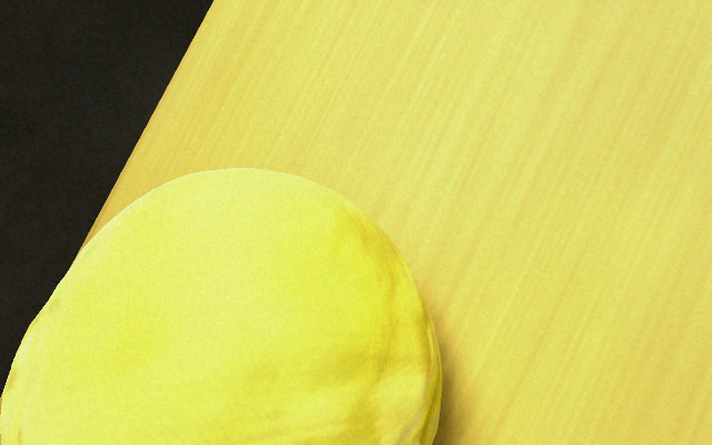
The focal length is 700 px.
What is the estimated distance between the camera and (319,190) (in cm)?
29.3

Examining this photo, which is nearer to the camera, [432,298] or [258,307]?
[258,307]

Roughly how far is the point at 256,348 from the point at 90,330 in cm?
7.1

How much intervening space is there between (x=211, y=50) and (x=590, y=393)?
29.7 cm

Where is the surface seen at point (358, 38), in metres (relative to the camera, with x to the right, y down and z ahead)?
(0.002, -0.105, 0.402)

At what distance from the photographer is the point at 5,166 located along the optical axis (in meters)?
0.882

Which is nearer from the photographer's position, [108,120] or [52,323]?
[52,323]

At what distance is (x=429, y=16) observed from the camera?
388 millimetres

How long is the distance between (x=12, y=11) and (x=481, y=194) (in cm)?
74.0

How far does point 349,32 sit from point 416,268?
14.7 centimetres

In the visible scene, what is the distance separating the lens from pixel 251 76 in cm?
42.3

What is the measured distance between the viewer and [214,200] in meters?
0.280

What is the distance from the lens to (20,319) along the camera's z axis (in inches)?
37.61

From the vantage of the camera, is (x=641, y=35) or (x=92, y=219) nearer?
(x=641, y=35)

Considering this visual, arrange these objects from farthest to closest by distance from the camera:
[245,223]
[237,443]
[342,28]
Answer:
1. [342,28]
2. [245,223]
3. [237,443]

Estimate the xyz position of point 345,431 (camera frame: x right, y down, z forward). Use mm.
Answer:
(-4, 72, 242)

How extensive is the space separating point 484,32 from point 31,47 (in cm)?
71.5

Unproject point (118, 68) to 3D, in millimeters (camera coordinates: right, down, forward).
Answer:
(-348, -226, 1029)

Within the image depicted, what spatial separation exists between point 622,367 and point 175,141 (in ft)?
0.929

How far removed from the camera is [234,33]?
43.7cm

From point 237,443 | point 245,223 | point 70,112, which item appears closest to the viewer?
point 237,443

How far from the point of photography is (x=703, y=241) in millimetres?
307

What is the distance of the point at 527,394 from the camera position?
317 mm
